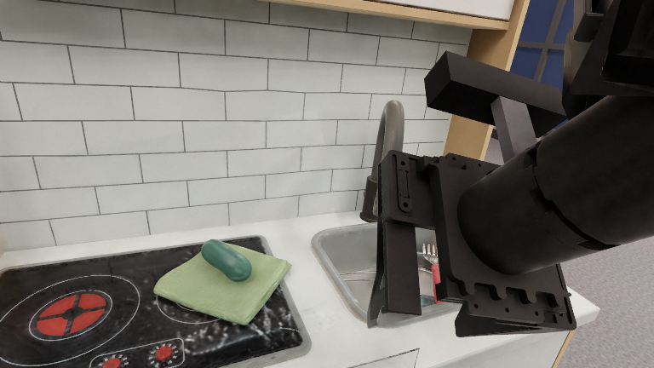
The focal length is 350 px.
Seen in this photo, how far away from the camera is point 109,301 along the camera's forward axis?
33.0cm

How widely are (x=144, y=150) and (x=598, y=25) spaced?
0.42 metres

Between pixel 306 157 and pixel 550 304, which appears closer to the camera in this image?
pixel 550 304

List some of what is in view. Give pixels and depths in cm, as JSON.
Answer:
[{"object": "green toy vegetable", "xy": [234, 268], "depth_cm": 34.7}]

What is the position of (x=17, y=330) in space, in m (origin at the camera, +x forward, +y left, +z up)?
(0.290, 0.260, -0.123)

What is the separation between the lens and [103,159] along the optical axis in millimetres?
388

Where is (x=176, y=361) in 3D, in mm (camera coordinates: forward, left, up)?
(278, 121, -143)

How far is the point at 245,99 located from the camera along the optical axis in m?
0.42

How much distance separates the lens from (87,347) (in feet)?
0.93

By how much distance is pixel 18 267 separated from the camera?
1.180 feet

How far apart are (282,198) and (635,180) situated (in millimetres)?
415

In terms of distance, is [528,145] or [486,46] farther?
[486,46]

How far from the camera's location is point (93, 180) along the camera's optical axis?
0.39 m

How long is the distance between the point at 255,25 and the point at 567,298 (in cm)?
38.5

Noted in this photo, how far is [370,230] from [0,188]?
43.5cm

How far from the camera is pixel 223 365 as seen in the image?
0.28 m

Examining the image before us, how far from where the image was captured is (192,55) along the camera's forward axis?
15.00 inches

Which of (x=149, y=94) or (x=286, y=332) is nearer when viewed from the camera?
(x=286, y=332)
